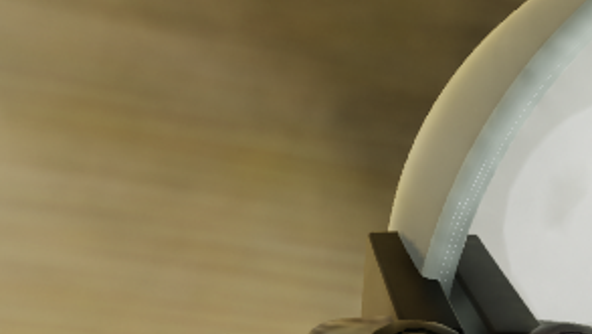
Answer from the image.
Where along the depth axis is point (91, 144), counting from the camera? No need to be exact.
~0.22 m
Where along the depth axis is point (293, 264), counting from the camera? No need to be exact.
~0.24 m
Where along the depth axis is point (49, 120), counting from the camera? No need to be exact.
~0.21 m
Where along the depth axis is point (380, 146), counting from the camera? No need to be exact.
~0.24 m
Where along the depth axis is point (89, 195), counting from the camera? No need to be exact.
~0.22 m
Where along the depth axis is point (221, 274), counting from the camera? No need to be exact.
~0.23 m
